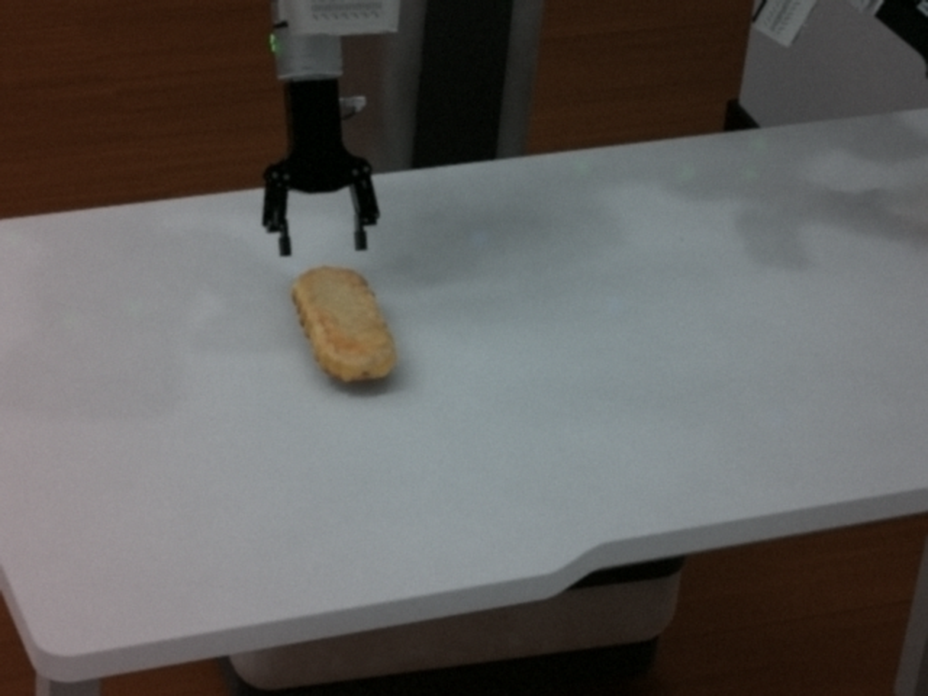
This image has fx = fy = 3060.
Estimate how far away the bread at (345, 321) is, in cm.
258.9
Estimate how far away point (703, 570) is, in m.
3.583
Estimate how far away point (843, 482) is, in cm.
246.4
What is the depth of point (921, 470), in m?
2.487
